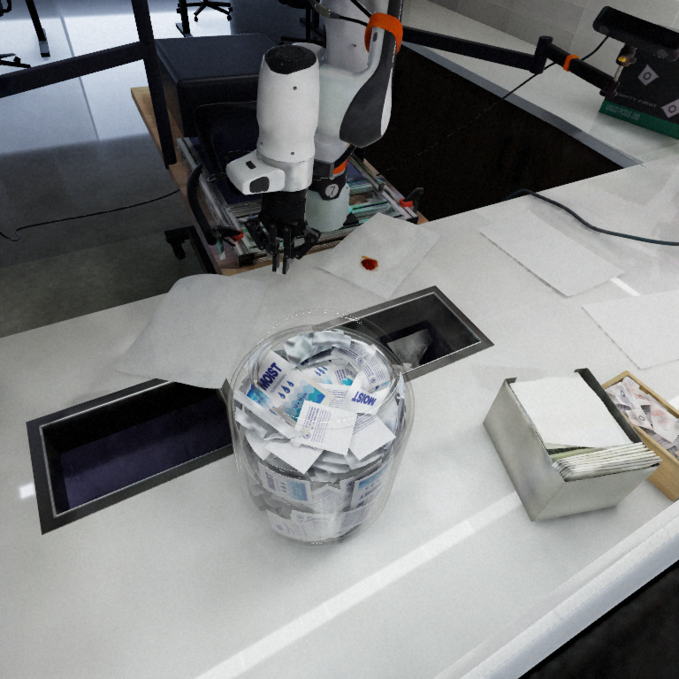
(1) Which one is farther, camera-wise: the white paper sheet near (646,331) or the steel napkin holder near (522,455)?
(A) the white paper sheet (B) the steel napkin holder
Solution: (A)
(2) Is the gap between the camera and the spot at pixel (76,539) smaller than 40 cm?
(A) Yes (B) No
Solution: (B)
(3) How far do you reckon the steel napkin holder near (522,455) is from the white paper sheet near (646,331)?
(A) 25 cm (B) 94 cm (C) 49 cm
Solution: (C)
